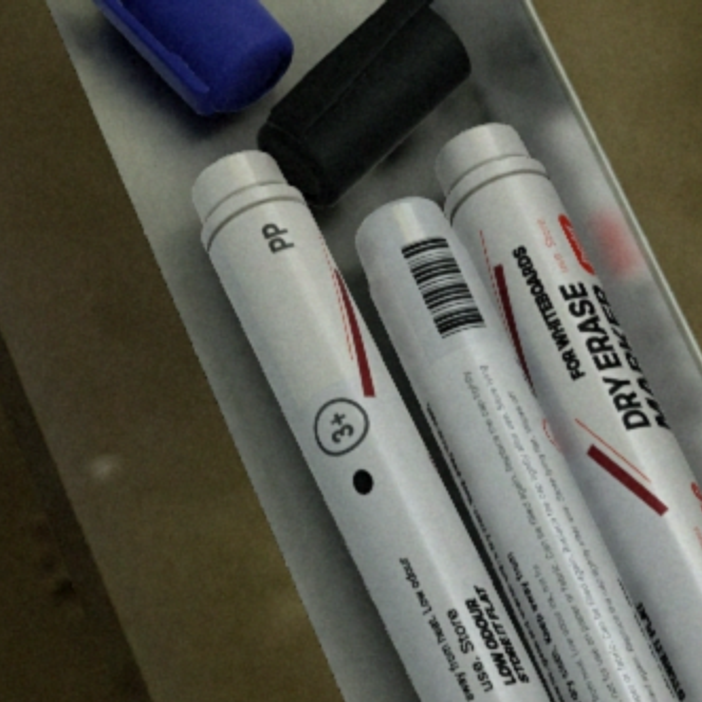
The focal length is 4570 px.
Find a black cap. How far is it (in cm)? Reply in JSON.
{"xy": [400, 68], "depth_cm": 65.9}
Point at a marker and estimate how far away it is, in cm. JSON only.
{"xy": [601, 620], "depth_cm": 61.8}
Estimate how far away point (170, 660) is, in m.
1.546
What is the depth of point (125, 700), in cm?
154.0
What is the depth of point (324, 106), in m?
0.653
